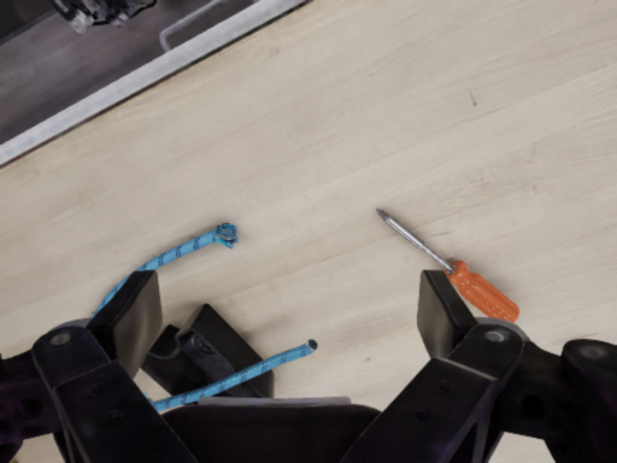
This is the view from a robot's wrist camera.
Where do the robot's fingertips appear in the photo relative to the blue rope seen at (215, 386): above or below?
Above

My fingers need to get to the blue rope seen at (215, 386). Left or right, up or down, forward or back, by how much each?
10 cm to the left, 26 cm down, 26 cm forward

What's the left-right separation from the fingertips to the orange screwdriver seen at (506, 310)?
21 cm to the right

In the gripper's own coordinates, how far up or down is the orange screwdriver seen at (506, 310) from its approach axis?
16 cm down

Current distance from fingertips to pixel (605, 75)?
37 cm

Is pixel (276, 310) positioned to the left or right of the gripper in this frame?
Left

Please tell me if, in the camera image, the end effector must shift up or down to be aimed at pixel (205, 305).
Down

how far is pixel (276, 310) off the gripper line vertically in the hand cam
20 cm down

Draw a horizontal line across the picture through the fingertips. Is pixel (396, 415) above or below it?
Below

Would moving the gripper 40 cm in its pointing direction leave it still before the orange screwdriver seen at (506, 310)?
No

